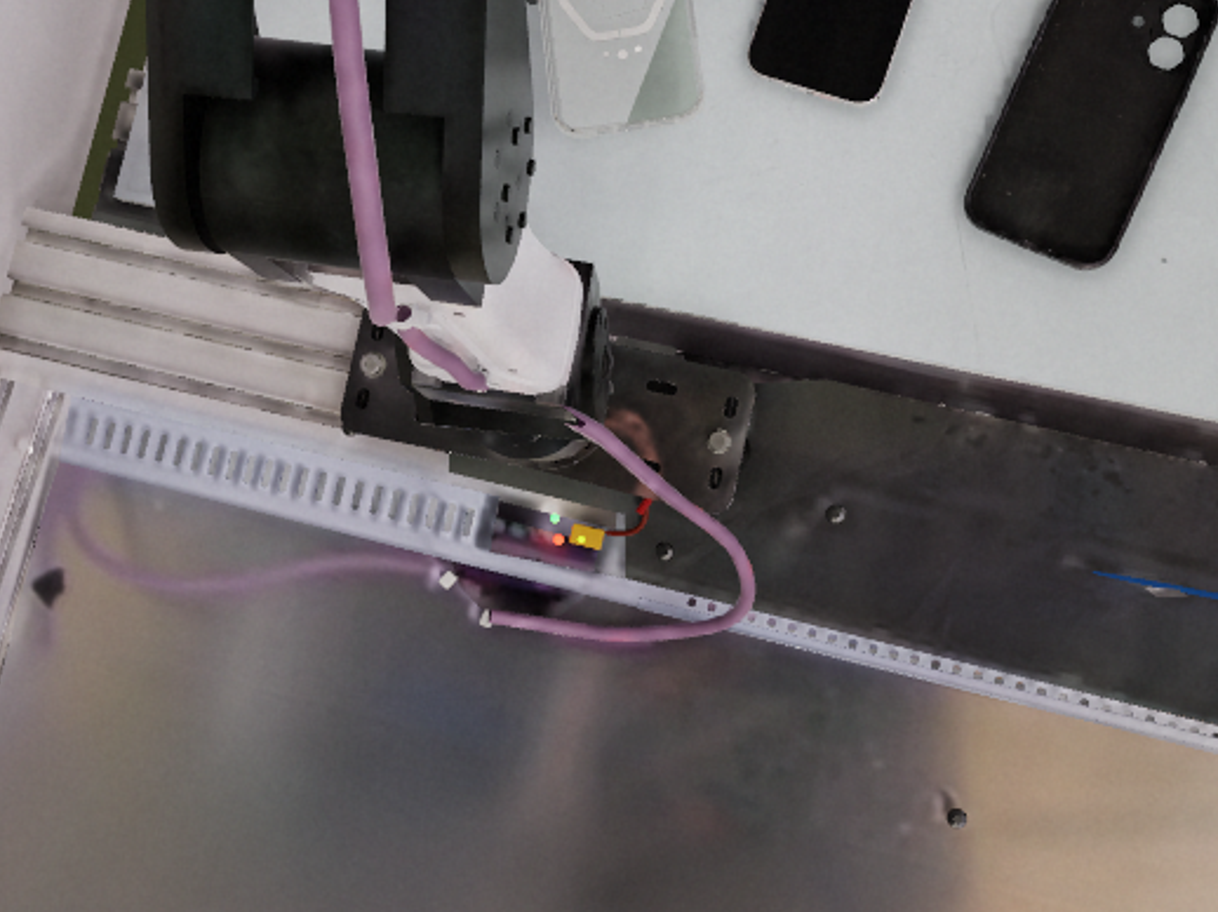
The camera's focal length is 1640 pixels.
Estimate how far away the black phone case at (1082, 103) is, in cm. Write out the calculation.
Actual size ≈ 7.7 cm
Opposite edges: (1018, 75), (1165, 140)
Size in pixels = √((1165 - 1018)² + (140 - 75)²) = 161 px
Depth = focal length × actual size / size in pixels = 1640 × 7.7 / 161 = 78.4 cm
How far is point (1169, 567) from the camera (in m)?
0.77
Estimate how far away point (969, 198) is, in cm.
80.4
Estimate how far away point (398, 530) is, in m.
0.84
